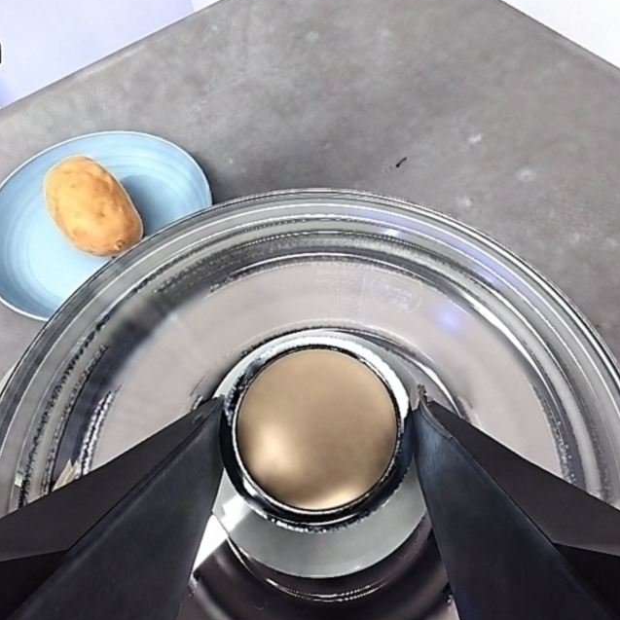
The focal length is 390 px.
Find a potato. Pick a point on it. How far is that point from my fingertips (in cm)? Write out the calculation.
Where the fingertips would meet: pixel (318, 411), depth ≈ 10.3 cm
Potato: pixel (104, 203), depth ≈ 30.0 cm
Forward = object depth - fingertip depth = 30.0 - 10.3 = 19.7 cm
Right of the fingertips ≈ -16.9 cm
Down from the fingertips ≈ -12.6 cm
Total distance = √(forward² + right² + down²) = √(19.7² + (-16.9)² + (-12.6)²) = 28.9 cm
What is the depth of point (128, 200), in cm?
32.4
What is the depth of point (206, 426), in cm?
8.2
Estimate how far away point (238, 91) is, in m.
0.422
